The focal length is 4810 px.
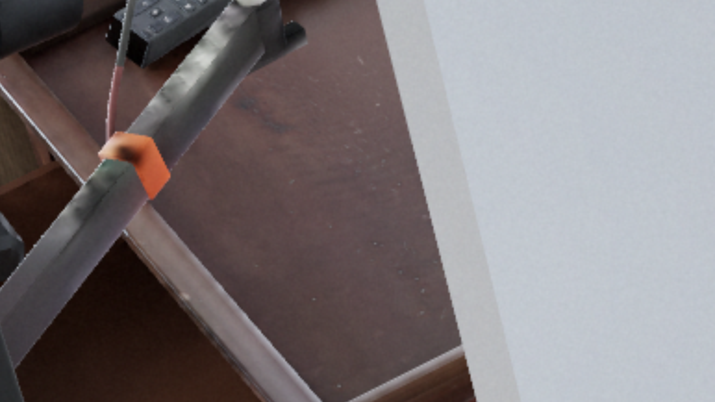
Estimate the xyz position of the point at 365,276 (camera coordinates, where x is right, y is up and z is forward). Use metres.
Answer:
(0.005, -0.044, 2.776)

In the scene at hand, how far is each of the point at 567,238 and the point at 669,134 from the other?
0.112 feet

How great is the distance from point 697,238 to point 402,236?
64.93 inches

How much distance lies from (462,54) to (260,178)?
178.2 cm

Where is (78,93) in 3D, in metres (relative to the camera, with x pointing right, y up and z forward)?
(-0.172, 0.066, 2.970)

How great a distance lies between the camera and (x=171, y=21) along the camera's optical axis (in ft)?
9.770

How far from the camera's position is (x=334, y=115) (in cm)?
290.1

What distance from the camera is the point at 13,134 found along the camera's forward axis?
3.350m

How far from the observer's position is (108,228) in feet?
7.028

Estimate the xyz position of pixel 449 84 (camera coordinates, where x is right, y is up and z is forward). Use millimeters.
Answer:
(21, 26, 1090)

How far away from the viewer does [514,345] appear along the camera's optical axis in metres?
1.139

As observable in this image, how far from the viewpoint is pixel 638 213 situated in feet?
3.730

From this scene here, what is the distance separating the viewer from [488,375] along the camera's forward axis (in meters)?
1.164

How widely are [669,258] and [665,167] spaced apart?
0.026m

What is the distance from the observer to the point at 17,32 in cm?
277.3

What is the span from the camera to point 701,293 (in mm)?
1159
